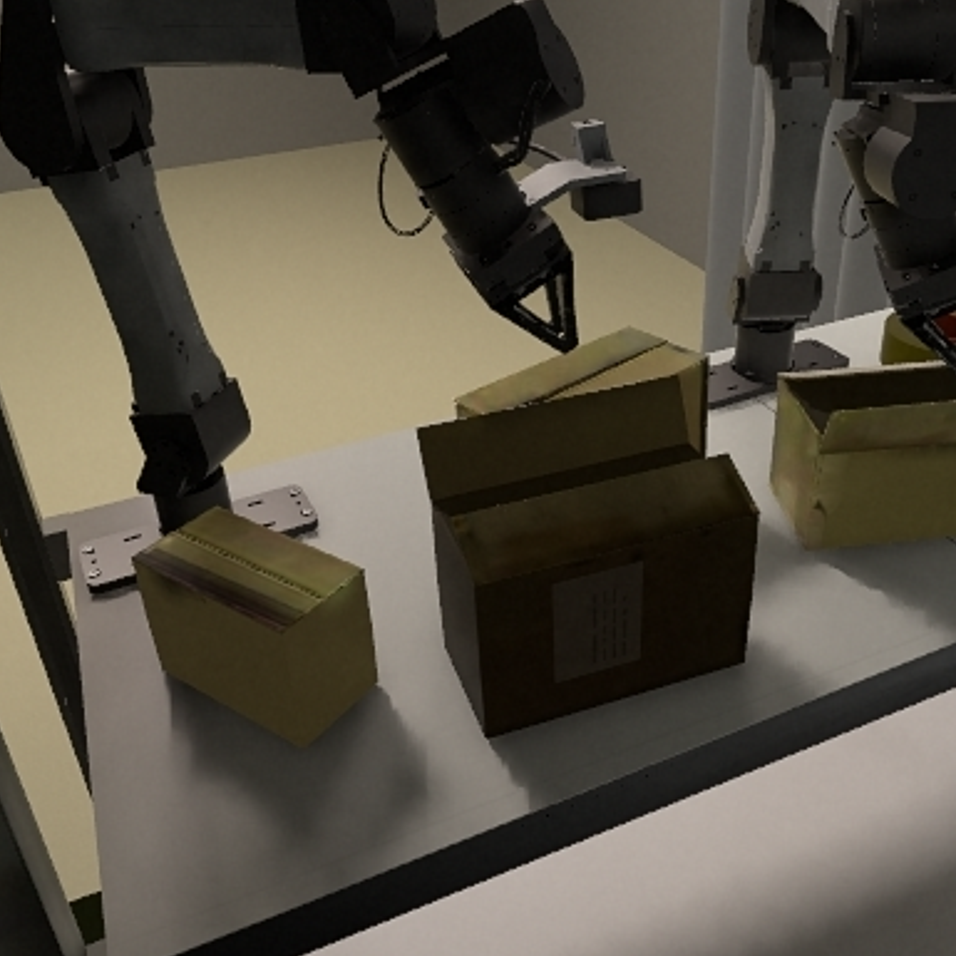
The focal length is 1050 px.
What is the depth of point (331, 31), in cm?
62.2
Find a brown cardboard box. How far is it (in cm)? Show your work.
Pixel: (607, 540)
Opposite edges: (437, 586), (759, 520)
Size in pixels = √((759 − 437)² + (586 − 520)²) = 329 px
Physical size ≈ 22.9 cm
Distance from the camera = focal length × physical size ÷ size in pixels = 1050 × 22.9 ÷ 329 = 73.1 cm
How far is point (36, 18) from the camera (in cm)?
67.3
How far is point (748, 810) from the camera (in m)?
1.251
